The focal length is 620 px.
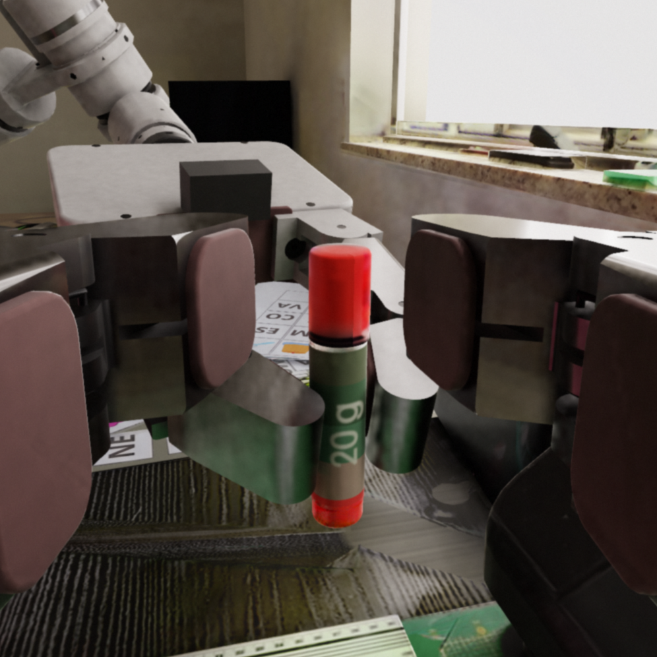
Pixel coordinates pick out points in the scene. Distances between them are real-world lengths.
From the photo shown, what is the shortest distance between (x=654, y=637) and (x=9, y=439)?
0.227 m

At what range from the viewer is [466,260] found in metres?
0.110

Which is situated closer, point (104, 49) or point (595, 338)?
point (595, 338)

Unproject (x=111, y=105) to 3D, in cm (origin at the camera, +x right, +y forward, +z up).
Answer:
(-17.7, 50.4, 18.1)

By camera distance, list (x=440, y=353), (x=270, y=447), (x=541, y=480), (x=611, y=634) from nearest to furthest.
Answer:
(x=440, y=353) → (x=270, y=447) → (x=611, y=634) → (x=541, y=480)

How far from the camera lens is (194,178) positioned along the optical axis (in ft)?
0.935

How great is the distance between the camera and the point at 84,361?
9.6 centimetres

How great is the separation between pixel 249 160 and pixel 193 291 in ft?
0.715

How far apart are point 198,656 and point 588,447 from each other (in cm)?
29.0

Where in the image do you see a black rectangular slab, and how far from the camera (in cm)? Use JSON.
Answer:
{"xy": [550, 161], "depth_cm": 56.9}

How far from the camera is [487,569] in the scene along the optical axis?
0.926ft

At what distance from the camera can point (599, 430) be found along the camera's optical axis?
0.235 feet

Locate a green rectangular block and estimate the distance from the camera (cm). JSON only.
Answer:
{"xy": [653, 177], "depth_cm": 41.9}

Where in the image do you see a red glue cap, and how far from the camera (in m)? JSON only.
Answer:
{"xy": [334, 289], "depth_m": 0.187}

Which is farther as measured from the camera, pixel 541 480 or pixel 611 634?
pixel 541 480

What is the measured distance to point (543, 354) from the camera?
0.107 m

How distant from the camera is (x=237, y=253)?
12.8 cm

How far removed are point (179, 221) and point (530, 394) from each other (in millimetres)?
78

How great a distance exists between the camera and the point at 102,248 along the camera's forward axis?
102 mm

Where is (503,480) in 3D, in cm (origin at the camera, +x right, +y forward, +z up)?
(11.9, 42.0, -10.4)
